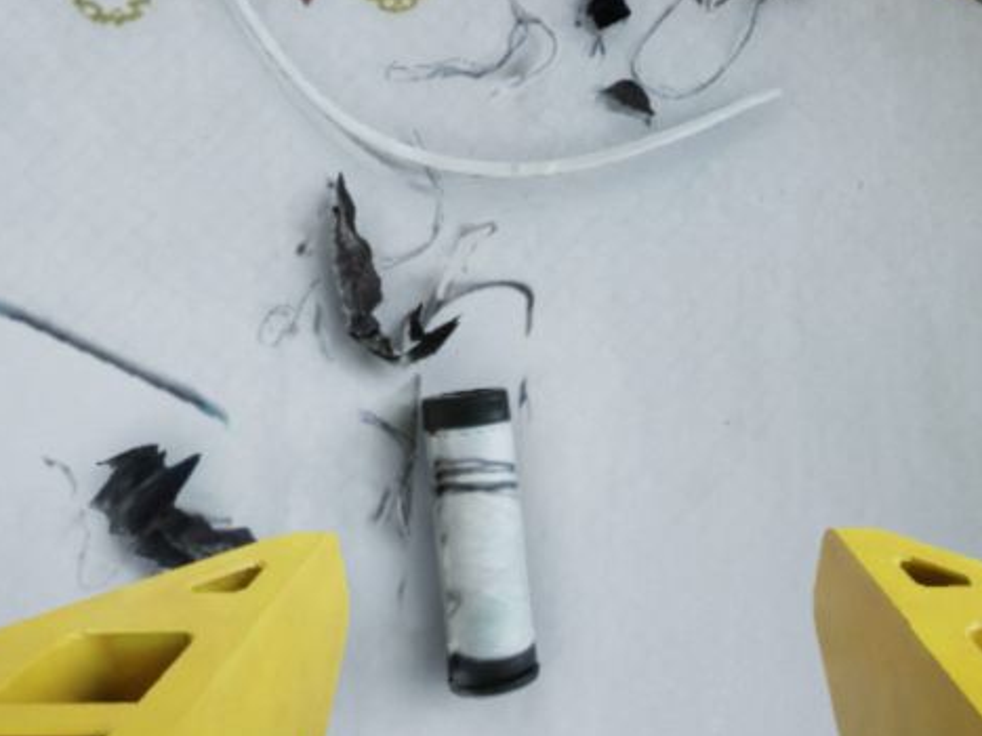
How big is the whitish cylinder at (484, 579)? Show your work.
Real span ≈ 6.1 cm
Endpoints: (465, 391), (496, 698)
Span in the image = √((496 - 465)² + (698 - 391)²) = 309 px
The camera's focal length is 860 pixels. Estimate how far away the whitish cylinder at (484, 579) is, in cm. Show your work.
Distance from the camera = focal length · real span / span in the image = 860 · 6.1 / 309 = 17.0 cm
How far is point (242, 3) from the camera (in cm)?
19.2
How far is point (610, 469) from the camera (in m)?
0.196
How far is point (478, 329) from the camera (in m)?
0.195
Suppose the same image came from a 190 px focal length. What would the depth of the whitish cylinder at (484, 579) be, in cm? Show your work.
Distance from the camera = focal length · real span / span in the image = 190 · 6.1 / 309 = 3.8 cm
